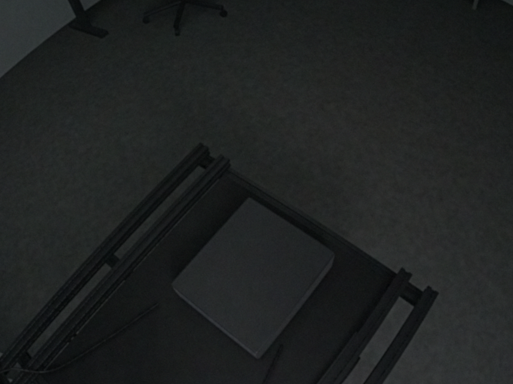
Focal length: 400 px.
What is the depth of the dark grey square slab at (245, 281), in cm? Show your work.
True span ≈ 26.4 cm
Edges: (213, 323), (292, 224)
Span in pixels = √((292 - 213)² + (323 - 224)²) = 127 px
Depth = focal length · true span / span in pixels = 400 · 26.4 / 127 = 83.1 cm
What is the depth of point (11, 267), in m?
1.882
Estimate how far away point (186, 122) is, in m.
2.085
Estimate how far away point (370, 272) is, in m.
0.814
